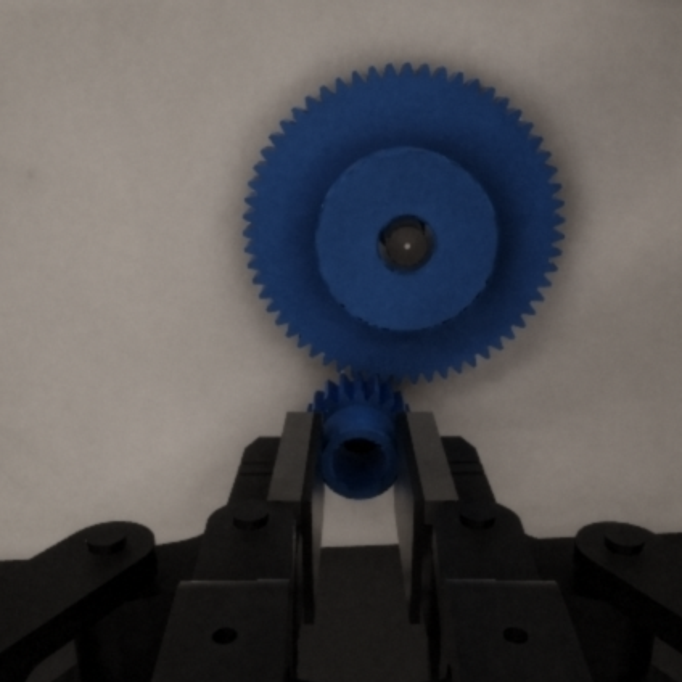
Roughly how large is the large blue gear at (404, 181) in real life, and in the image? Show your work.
Physical size ~ 6.0 cm
Edge pixels: (404, 63), (404, 375)
Size in pixels = 375 - 63 = 312 px
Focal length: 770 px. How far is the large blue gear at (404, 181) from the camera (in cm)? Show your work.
Distance = focal length * physical size / size in pixels = 770 * 6.0 / 312 = 14.8 cm
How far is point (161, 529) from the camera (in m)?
0.186
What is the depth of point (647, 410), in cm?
17.4
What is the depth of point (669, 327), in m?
0.167
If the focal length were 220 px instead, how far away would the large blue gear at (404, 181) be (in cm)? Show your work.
Distance = focal length * physical size / size in pixels = 220 * 6.0 / 312 = 4.2 cm
